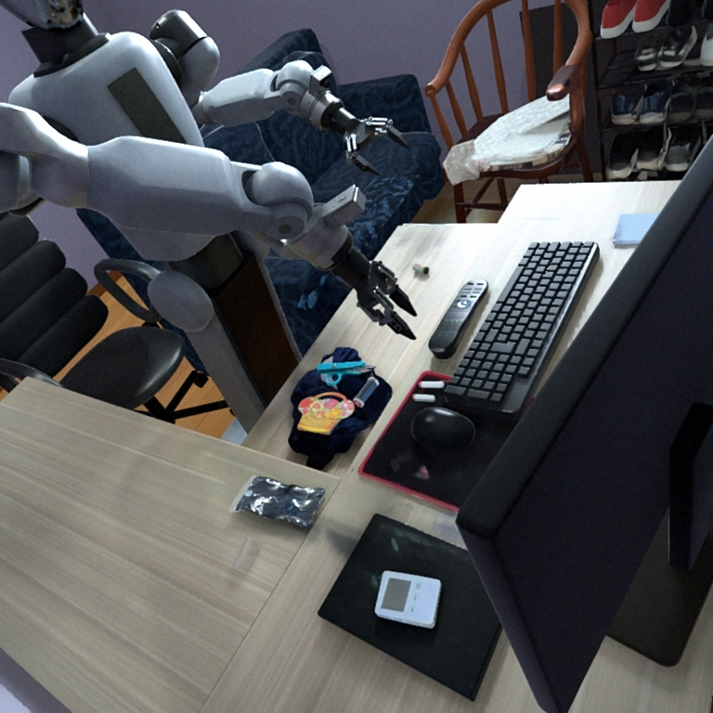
(1) Which is the far one, the white crumpled covering at <525, 123> or the shiny dark pouch at <268, 503>?
Solution: the white crumpled covering
(2) Which is closer: the surface at <123, 36>, the black computer mouse at <432, 430>?
Solution: the black computer mouse at <432, 430>
(3) Compared to the white digital timer at <397, 602>, how much farther from the lens is the surface at <516, 386>? Report lengths in m.
Solution: around 0.173 meters
(4) How long would a straight line from the surface at <177, 248> to the black keyboard at <520, 343> be? Report lengths in m.
Solution: around 0.673 meters
(5) Tell me the depth offset from the surface at <535, 371> to the remote control at <456, 317>. Report lengths in m.
Solution: around 0.144 meters
